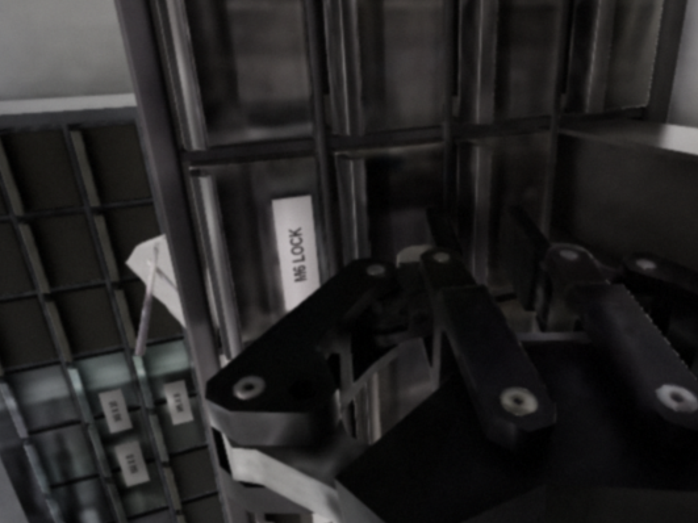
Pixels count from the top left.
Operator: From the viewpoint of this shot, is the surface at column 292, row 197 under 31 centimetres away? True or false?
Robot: true
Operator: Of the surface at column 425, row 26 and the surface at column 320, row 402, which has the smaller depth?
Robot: the surface at column 320, row 402
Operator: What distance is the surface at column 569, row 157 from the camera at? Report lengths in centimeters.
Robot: 22.6 centimetres
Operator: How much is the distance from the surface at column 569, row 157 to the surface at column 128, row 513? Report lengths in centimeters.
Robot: 48.4 centimetres
